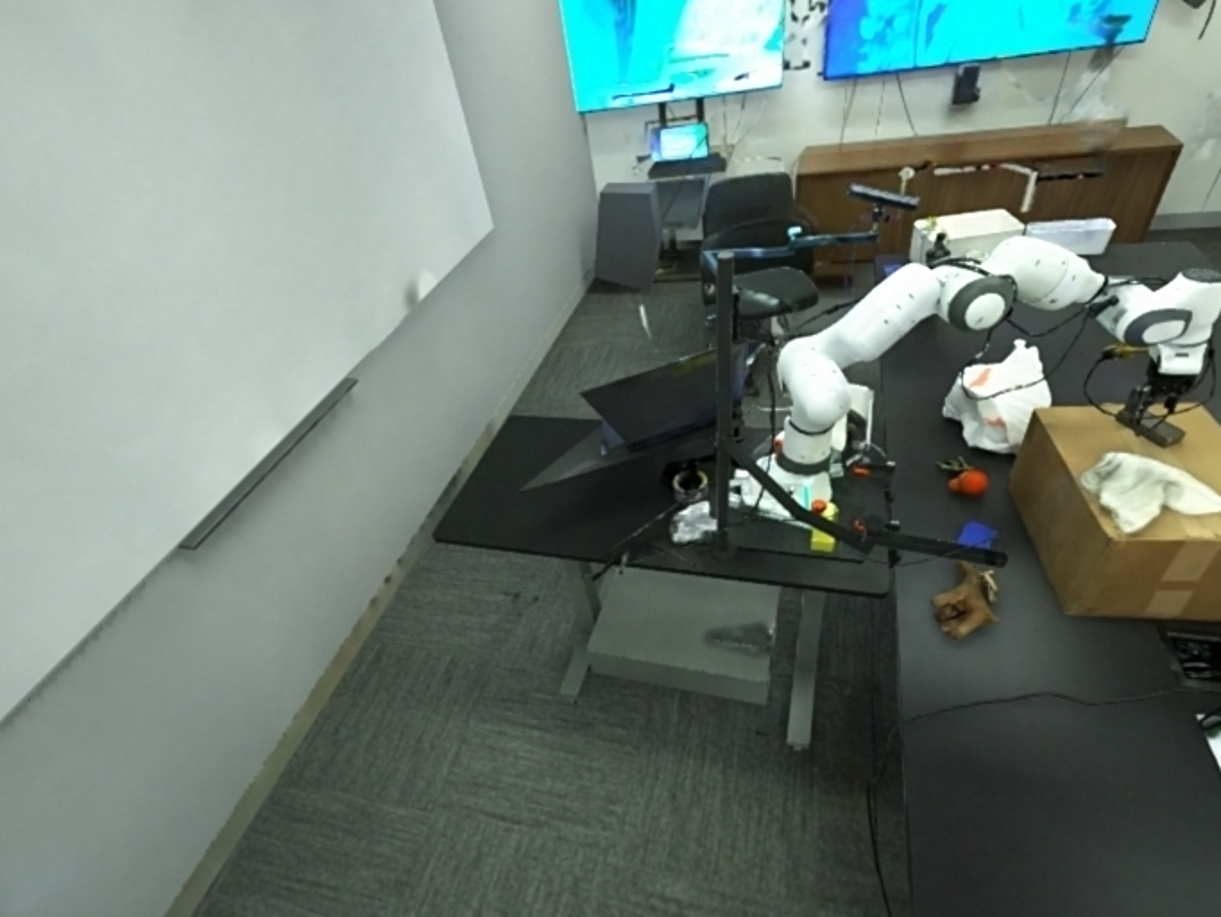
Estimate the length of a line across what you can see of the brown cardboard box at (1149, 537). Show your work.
Physical span ≈ 40.6 cm
Opposite edges: (1149, 440), (1149, 617)
Span in pixels = 617 - 440 = 177 px
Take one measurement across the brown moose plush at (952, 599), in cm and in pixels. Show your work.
Physical span ≈ 14.8 cm
Opposite edges: (930, 599), (994, 599)
Span in pixels = 994 - 930 = 64 px
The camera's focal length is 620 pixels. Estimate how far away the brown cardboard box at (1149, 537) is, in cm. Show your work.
Depth = focal length * physical span / span in pixels = 620 * 40.6 / 177 = 142.2 cm
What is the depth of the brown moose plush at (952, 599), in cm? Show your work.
Depth = focal length * physical span / span in pixels = 620 * 14.8 / 64 = 143.4 cm
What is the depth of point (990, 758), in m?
1.252
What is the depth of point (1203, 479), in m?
1.346
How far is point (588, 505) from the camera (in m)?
1.763
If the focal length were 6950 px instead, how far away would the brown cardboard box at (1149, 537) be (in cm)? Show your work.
Depth = focal length * physical span / span in pixels = 6950 * 40.6 / 177 = 1594.2 cm
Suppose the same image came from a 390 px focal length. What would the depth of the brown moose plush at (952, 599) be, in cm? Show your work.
Depth = focal length * physical span / span in pixels = 390 * 14.8 / 64 = 90.2 cm
